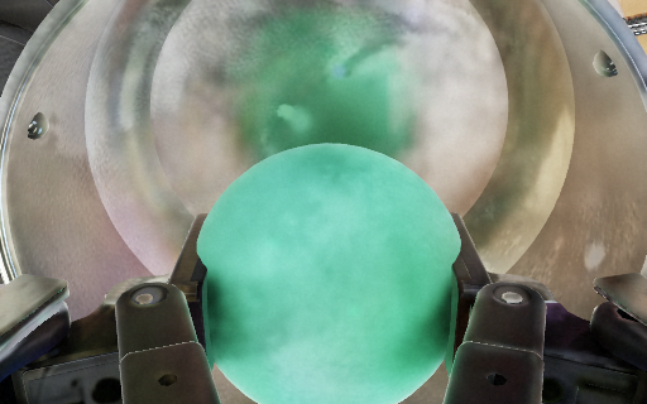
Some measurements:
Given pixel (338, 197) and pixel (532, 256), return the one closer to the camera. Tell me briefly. Pixel (338, 197), I think.
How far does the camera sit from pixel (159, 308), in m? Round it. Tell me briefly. It's 0.11 m away.
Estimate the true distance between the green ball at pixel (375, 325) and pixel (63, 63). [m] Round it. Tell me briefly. roughly 0.08 m
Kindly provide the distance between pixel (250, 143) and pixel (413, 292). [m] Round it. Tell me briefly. I get 0.08 m.
